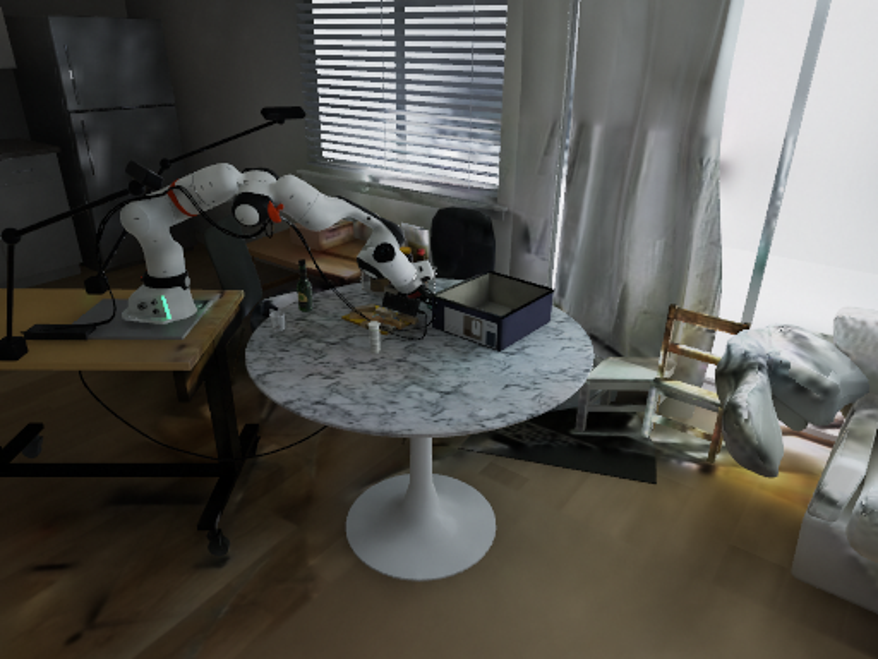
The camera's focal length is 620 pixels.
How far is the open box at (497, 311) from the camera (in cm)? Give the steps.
Actual size ≈ 36.3 cm
Edge pixels: (434, 293), (543, 324)
Size in pixels = √((543 − 434)² + (324 − 293)²) = 113 px
Distance = focal length × actual size / size in pixels = 620 × 36.3 / 113 = 199.2 cm
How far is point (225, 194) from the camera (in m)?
1.782
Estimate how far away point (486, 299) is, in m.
2.181
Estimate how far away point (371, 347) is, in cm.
181.9
